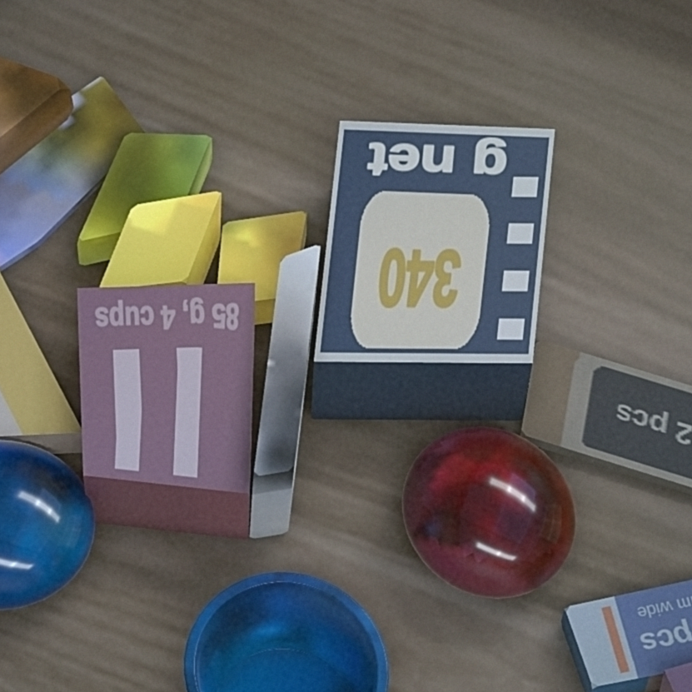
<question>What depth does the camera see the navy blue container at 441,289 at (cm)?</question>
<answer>106.3 cm</answer>
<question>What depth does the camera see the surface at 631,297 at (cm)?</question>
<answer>111.6 cm</answer>
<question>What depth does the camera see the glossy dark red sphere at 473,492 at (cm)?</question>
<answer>103.5 cm</answer>
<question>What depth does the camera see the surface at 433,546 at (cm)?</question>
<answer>103.6 cm</answer>
